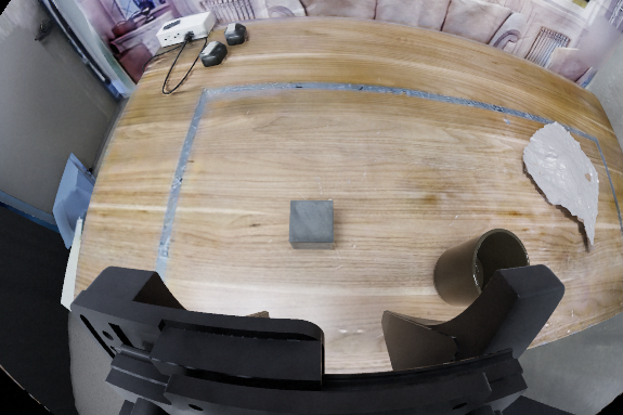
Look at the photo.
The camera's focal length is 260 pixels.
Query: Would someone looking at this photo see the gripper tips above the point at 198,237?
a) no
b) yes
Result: a
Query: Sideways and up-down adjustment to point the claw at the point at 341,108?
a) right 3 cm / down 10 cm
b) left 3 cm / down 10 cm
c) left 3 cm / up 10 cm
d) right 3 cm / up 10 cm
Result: d
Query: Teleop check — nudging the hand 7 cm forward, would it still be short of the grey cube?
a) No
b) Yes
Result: b
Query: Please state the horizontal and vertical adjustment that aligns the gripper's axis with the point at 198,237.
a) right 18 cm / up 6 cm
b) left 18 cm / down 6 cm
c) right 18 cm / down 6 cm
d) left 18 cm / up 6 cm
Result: b
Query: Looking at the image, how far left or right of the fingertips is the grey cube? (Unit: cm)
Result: Left 2 cm.
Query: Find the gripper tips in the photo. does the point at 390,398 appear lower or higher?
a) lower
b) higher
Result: a
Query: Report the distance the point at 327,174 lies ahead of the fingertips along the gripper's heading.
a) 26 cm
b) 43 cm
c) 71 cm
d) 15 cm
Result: a
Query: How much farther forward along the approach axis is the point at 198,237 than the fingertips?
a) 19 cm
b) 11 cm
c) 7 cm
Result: a
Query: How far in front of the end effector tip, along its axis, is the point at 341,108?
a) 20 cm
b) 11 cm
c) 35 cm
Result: c
